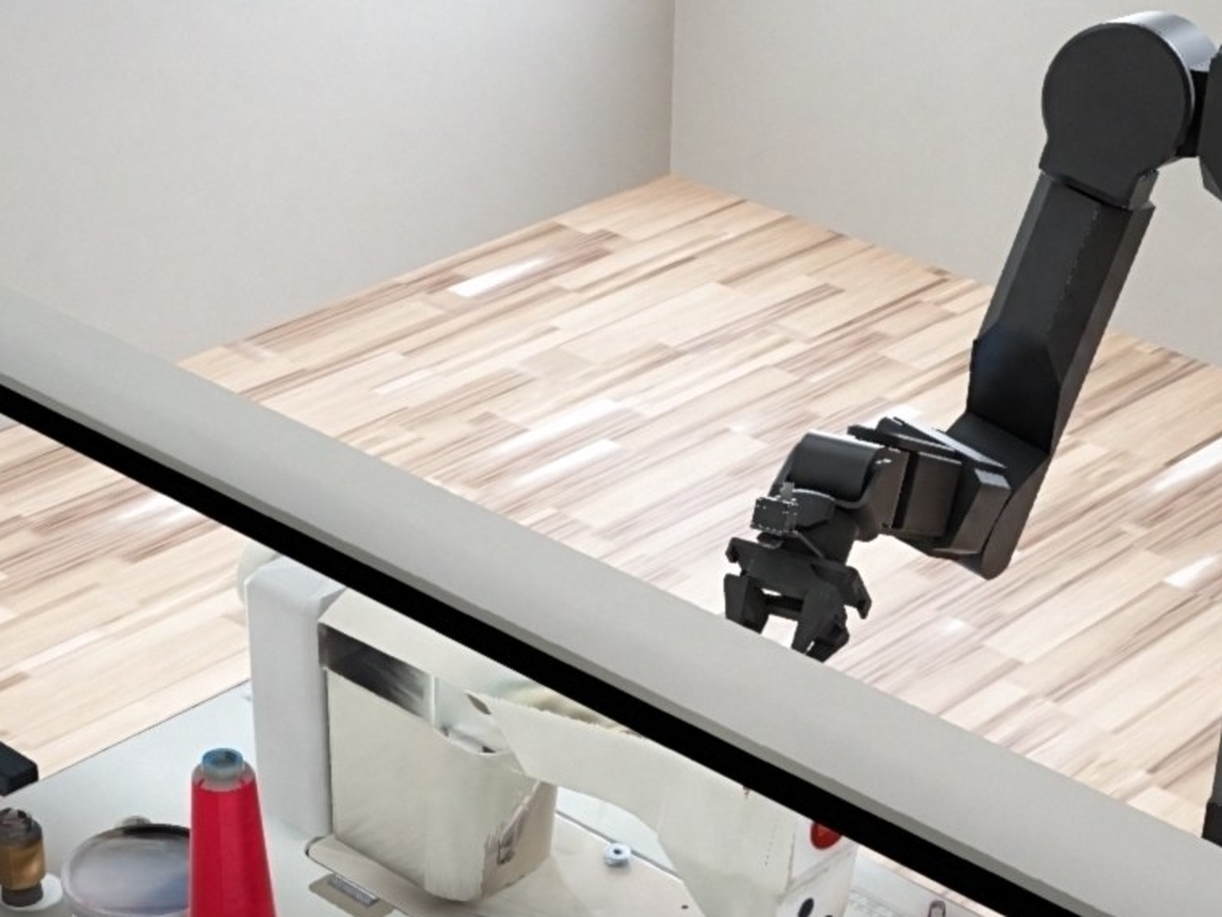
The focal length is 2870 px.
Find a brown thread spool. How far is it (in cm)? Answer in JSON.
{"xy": [18, 859], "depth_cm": 211.1}
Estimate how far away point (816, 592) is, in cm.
207.6
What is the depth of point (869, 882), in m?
2.20
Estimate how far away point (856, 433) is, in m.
2.18
